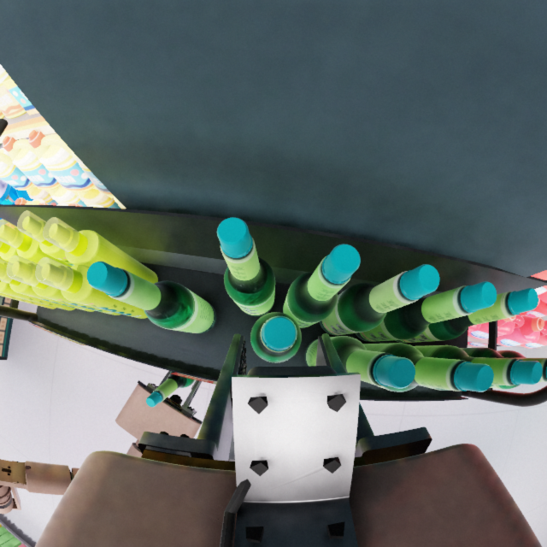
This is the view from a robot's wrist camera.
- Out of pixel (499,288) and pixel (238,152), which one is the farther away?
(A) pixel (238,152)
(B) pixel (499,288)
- B
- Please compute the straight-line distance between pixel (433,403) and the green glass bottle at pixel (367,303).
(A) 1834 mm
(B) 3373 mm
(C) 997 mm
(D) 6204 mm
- A
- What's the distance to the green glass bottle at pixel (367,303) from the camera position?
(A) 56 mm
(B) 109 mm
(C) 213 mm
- C
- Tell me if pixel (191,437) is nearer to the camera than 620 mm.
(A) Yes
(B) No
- A
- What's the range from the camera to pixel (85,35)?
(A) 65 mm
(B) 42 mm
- A
